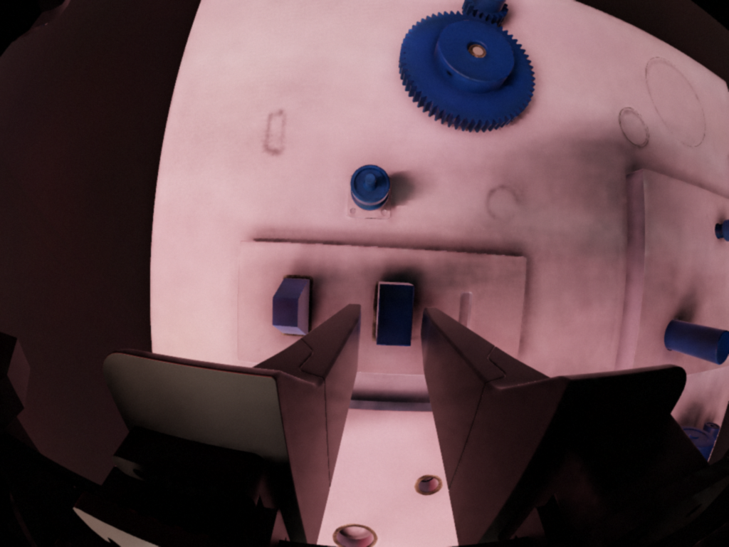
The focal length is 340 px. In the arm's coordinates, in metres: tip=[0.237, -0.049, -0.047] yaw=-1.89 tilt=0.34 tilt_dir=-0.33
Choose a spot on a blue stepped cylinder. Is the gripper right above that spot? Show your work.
Blue stepped cylinder: pixel (371, 177)
Going straight down, the gripper lands at: (388, 313)
Gap right in the picture ≈ -0.009 m
Gap up in the picture ≈ 0.046 m
Picture right, in the arm's axes = (cos(yaw), sin(yaw)) = (cos(-1.89), sin(-1.89)) = (-0.314, -0.949)
Picture up, in the arm's axes = (-sin(yaw), cos(yaw)) = (0.949, -0.314)
Move = gap right × picture right + gap up × picture up = -0.009 × (-0.314, -0.949) + 0.046 × (0.949, -0.314) = (0.046, -0.006) m
Target = tip + move = (0.237, -0.049) + (0.046, -0.006) = (0.283, -0.055) m
Length of the move = √(0.046² + (-0.006)²) = 0.046 m
Lined up (within 0.02 m)? 0.046 ≥ 0.02, so no
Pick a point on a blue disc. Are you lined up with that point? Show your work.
Blue disc: pixel (488, 83)
Going straight down, the gripper lands at: (388, 313)
Gap right in the picture ≈ 0.036 m
Gap up in the picture ≈ 0.093 m
Picture right, in the arm's axes = (cos(yaw), sin(yaw)) = (cos(-1.89), sin(-1.89)) = (-0.314, -0.949)
Picture up, in the arm's axes = (-sin(yaw), cos(yaw)) = (0.949, -0.314)
Move = gap right × picture right + gap up × picture up = 0.036 × (-0.314, -0.949) + 0.093 × (0.949, -0.314) = (0.077, -0.063) m
Target = tip + move = (0.237, -0.049) + (0.077, -0.063) = (0.314, -0.112) m
Length of the move = √(0.077² + (-0.063)²) = 0.099 m
Lined up (within 0.02 m)? 0.099 ≥ 0.02, so no
